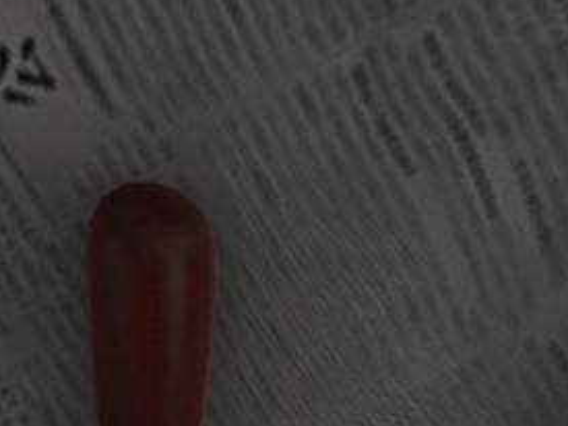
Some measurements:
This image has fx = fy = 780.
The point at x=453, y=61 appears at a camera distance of 15.6 centimetres.
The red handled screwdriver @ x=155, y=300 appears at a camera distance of 13.4 centimetres.
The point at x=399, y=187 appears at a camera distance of 15.9 centimetres.
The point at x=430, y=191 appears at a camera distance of 16.0 centimetres.
